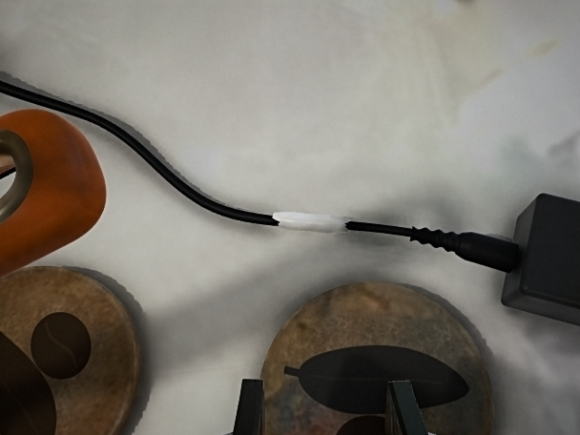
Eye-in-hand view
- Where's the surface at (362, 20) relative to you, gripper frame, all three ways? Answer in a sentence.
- Getting the fingertips onto the surface at (362, 20) requires moving 0.025m right, 0.133m up and 0.162m forward.
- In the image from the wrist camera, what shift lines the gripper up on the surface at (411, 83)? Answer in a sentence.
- The planar move that aligns the end effector with the surface at (411, 83) is 0.049m right and 0.100m up.
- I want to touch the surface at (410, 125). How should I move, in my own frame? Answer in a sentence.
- For the jaws to reach the surface at (410, 125), they need to travel 0.047m right, 0.079m up and 0.120m forward.
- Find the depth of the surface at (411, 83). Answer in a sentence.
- The distance between the lens and the surface at (411, 83) is 0.274m.
